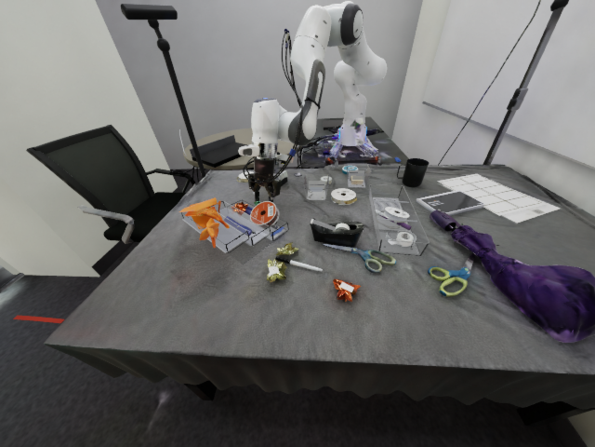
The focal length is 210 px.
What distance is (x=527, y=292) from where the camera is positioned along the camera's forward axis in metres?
0.444

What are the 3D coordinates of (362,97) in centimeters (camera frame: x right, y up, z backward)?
(32.6, 63.5, -105.9)

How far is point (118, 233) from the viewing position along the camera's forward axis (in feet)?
3.963

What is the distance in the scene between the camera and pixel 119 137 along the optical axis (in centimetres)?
131.2

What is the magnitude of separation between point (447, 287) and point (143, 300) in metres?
0.766

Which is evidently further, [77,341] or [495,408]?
[495,408]

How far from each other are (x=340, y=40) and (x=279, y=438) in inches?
59.36

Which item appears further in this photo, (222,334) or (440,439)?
(440,439)

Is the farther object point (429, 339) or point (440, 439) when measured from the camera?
point (440, 439)

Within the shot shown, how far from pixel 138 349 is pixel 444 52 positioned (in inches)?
93.14

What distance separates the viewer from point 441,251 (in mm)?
614

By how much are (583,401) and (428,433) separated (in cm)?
54.9

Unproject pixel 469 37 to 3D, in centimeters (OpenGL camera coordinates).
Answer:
(106.5, 114.6, -129.8)

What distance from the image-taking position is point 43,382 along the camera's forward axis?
3.386 feet

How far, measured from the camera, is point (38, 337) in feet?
3.972

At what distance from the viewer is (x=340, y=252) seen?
632 millimetres

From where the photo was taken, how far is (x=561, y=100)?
31.73 inches
